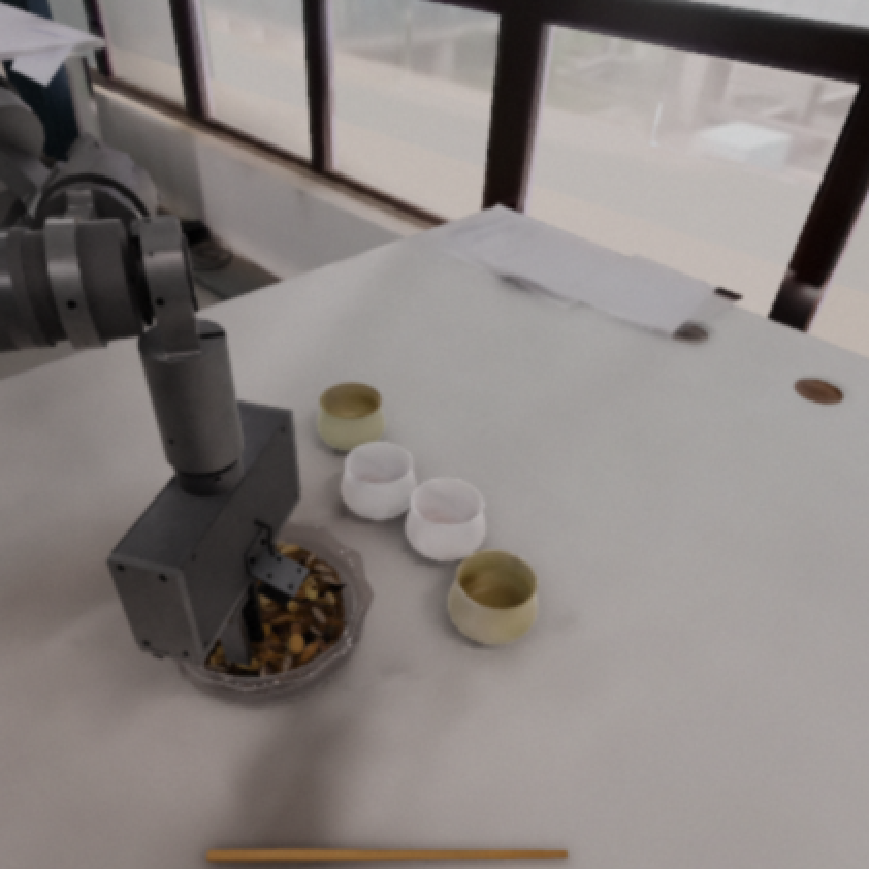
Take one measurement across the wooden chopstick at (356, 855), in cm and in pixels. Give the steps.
Actual span ≈ 24.3 cm
Endpoints: (206, 855), (567, 855)
Span in pixels = 567 - 206 = 361 px
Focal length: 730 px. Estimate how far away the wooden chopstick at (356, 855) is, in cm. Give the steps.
Distance from the camera = focal length · actual span / span in pixels = 730 · 24.3 / 361 = 49.1 cm
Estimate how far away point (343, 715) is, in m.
0.58
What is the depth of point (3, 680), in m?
0.59
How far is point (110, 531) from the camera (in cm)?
72.6
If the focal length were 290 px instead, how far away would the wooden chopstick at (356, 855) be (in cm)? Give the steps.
Distance from the camera = focal length · actual span / span in pixels = 290 · 24.3 / 361 = 19.5 cm
